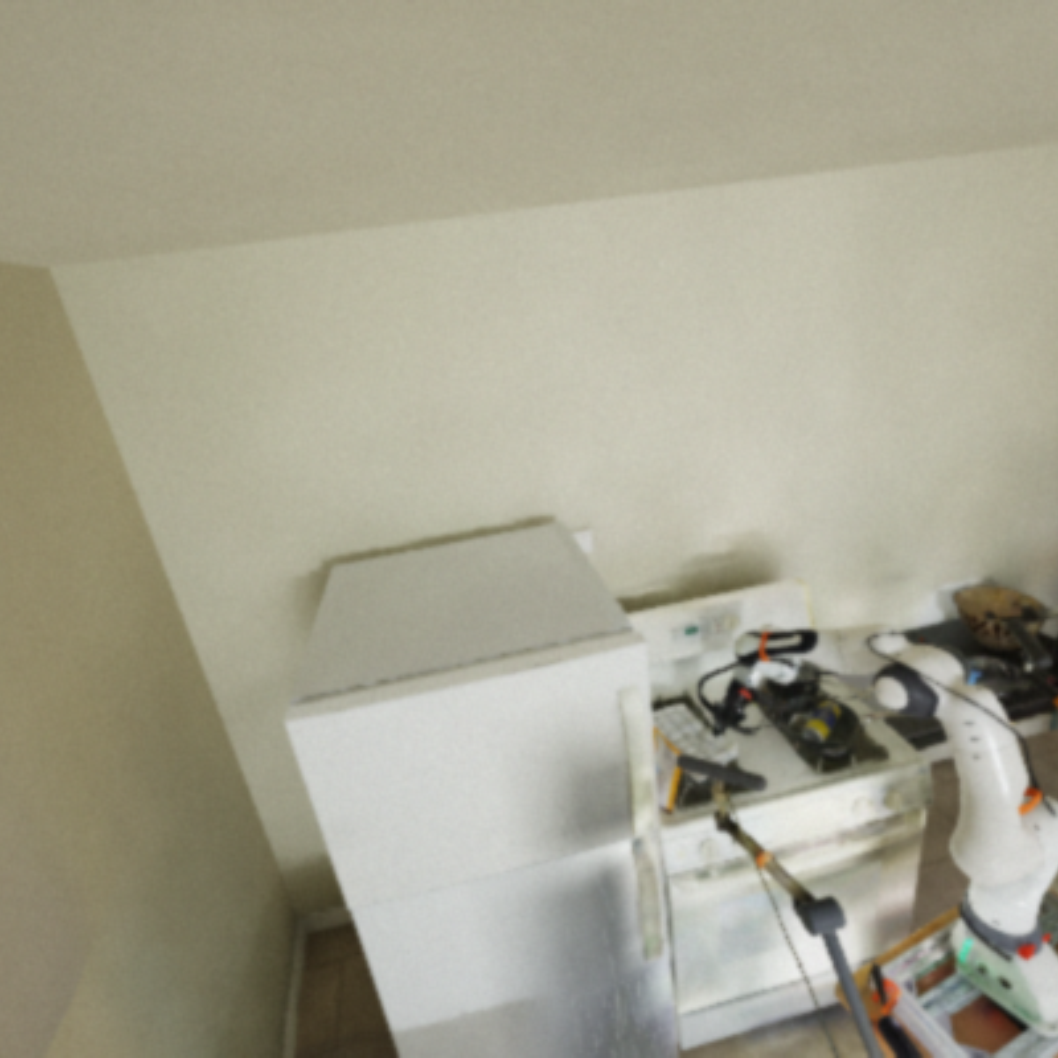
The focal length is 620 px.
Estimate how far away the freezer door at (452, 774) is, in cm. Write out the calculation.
Real span ≈ 70.0 cm
Opposite edges: (312, 807), (652, 729)
Apparent span = √((652 − 312)² + (807 − 729)²) = 349 px
Distance from the camera = focal length × real span / apparent span = 620 × 70.0 / 349 = 124.4 cm
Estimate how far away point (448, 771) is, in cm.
124.5
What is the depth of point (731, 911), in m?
1.666
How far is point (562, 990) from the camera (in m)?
1.537
